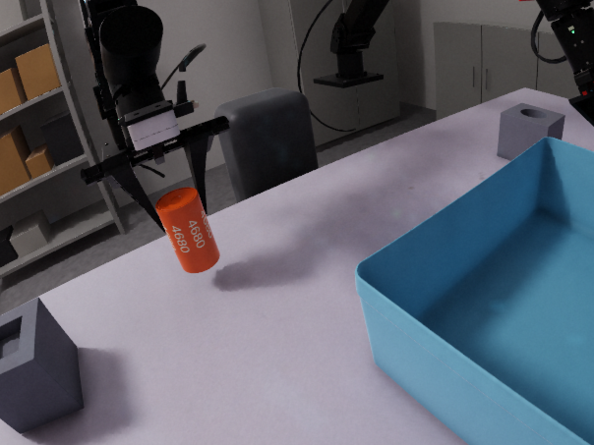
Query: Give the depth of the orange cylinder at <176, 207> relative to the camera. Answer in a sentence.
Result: The camera's distance to the orange cylinder at <176, 207> comes out to 32.8 cm.
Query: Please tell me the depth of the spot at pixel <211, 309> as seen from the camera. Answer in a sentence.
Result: The spot at pixel <211, 309> has a depth from the camera of 36.1 cm.
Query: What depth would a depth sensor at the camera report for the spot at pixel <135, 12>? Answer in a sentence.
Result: The camera sees the spot at pixel <135, 12> at a depth of 27.7 cm.
